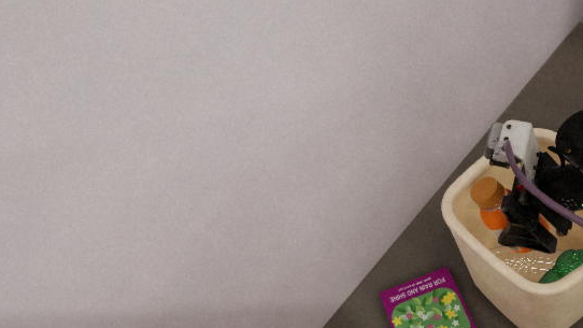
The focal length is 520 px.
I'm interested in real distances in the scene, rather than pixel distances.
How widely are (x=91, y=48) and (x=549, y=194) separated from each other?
0.513 meters

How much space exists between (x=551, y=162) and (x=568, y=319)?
0.275 m

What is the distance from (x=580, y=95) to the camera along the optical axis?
1.026 meters

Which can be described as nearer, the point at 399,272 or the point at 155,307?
the point at 155,307

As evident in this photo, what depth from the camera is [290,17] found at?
59.1 centimetres

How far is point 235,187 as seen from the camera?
0.654 meters

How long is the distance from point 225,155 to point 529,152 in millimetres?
355

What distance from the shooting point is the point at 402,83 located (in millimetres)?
792

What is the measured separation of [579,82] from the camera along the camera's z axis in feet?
3.423

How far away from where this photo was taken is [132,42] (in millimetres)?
483

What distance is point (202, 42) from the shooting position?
1.741ft

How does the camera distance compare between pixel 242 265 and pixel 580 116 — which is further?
pixel 242 265

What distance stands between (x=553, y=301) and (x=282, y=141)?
39.7 cm

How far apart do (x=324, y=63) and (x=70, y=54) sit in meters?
0.311

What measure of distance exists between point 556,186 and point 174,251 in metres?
0.458

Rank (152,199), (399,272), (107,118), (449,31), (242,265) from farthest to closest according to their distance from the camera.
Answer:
(399,272) → (449,31) → (242,265) → (152,199) → (107,118)

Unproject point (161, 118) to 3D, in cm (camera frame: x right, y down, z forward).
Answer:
(-13.2, -4.6, 53.9)

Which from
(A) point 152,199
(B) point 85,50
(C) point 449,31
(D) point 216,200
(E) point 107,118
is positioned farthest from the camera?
(C) point 449,31

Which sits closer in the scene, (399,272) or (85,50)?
(85,50)

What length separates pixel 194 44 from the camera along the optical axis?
52.5 cm

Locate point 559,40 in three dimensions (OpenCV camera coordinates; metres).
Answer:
(0.578, -0.266, 1.105)

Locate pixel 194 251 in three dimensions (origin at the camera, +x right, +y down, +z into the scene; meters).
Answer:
(-0.122, 0.110, 0.657)

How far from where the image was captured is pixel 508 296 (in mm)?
707
